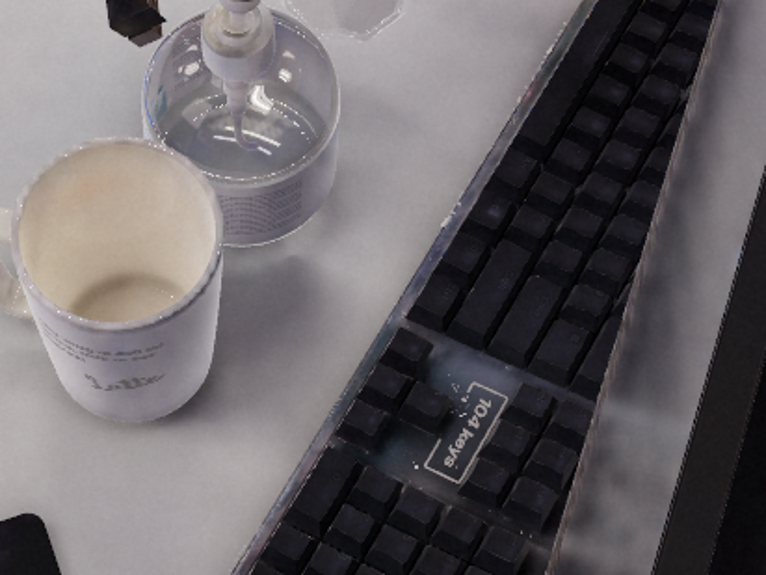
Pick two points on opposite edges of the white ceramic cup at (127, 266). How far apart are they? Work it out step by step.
True span ≈ 8.9 cm
Endpoints: (37, 329), (219, 203)
Span in pixels = √((219 - 37)² + (329 - 203)²) = 221 px
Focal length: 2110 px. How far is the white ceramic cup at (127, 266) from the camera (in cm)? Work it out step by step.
Depth = focal length × true span / span in pixels = 2110 × 8.9 / 221 = 85.0 cm
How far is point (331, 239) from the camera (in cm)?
95.0
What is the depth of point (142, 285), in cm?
93.7
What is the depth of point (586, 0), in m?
0.980
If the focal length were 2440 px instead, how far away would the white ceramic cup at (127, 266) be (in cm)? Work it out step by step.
Depth = focal length × true span / span in pixels = 2440 × 8.9 / 221 = 98.3 cm
